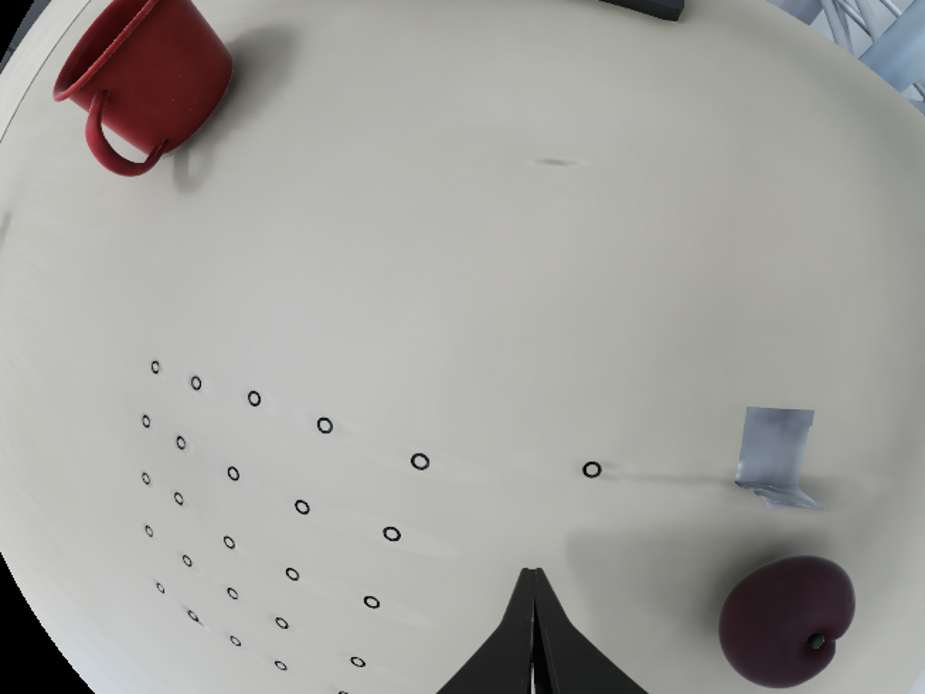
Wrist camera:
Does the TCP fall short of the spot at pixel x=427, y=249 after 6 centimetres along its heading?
No.

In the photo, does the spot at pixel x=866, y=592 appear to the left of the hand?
No.

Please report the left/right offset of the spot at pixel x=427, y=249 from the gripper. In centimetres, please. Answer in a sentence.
Relative to the jaws, the side-to-side position of the spot at pixel x=427, y=249 is 3.7 centimetres left.

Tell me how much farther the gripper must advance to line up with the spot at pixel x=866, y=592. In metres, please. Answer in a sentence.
Moving straight along its axis, the tool tip reaches the level of the spot at pixel x=866, y=592 after 0.031 metres.

